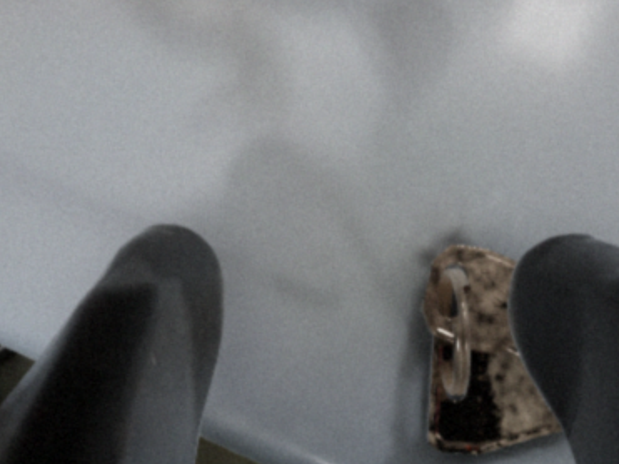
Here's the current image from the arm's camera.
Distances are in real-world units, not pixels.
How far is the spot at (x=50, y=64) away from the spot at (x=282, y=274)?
About 0.073 m apart.
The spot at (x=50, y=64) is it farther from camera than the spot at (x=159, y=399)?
Yep.
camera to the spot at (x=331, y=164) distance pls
That's 0.154 m.
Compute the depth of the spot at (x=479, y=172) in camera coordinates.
Close to 0.153 m.
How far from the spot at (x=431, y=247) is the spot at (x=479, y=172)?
0.020 m or so.
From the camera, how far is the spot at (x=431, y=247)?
It's about 0.149 m away.
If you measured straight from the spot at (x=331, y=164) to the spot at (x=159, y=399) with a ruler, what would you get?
That's roughly 0.090 m.
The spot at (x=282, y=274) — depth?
The camera is 0.148 m from the spot at (x=282, y=274).
